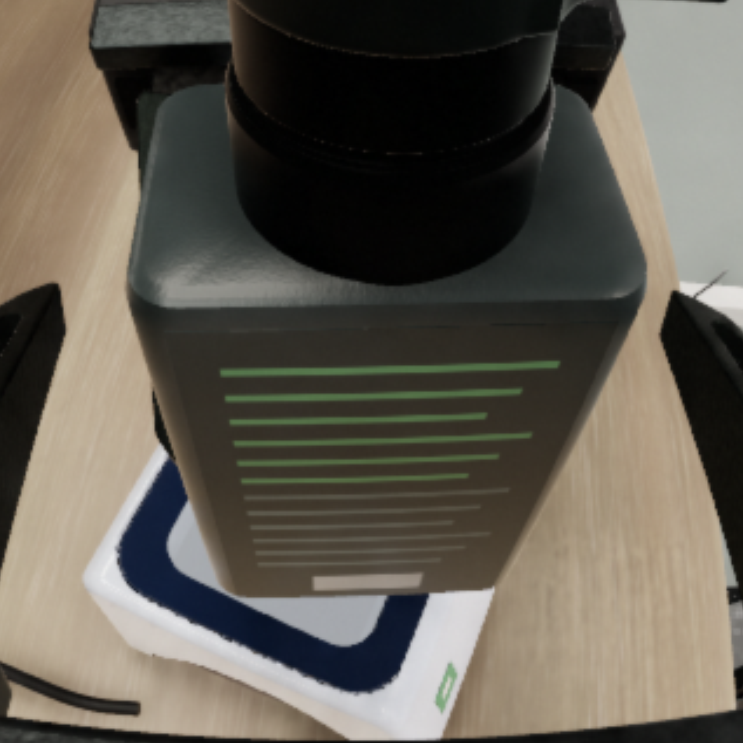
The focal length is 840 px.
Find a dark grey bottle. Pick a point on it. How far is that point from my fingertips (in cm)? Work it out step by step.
Where the fingertips would meet: at (369, 315), depth ≈ 12.7 cm
Dark grey bottle: at (500, 387), depth ≈ 9.8 cm
Ahead = object depth − fingertip depth = 9.8 − 12.7 = -2.9 cm
Right of the fingertips ≈ 1.4 cm
Down from the fingertips ≈ 0.8 cm
Distance = √(ahead² + right² + down²) = √((-2.9)² + 1.4² + 0.8²) = 3.3 cm
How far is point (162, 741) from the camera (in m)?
0.049
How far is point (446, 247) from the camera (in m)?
0.084
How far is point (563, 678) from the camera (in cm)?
25.0
